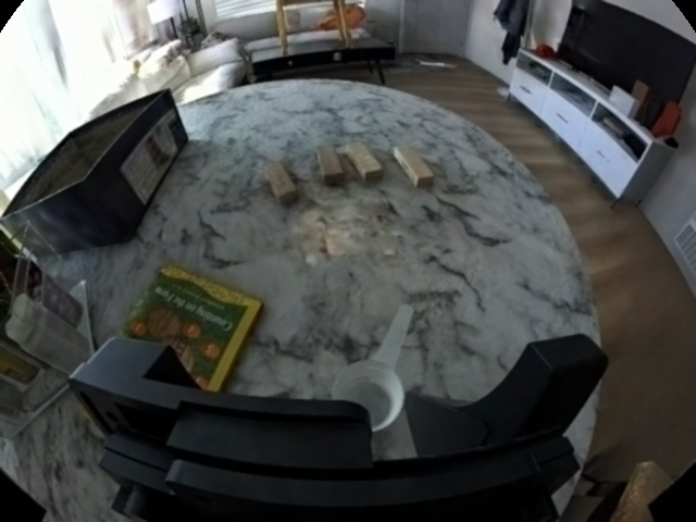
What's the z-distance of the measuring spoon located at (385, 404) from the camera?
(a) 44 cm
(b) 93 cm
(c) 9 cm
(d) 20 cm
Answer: d
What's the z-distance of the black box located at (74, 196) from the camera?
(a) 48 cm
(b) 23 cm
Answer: b
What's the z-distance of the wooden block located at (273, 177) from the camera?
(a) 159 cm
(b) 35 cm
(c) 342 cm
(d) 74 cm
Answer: b
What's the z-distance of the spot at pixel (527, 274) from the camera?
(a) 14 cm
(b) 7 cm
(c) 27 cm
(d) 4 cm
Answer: c
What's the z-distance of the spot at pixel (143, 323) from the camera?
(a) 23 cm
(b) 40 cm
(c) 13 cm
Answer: a
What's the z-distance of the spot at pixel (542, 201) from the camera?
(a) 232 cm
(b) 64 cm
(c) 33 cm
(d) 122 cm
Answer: c
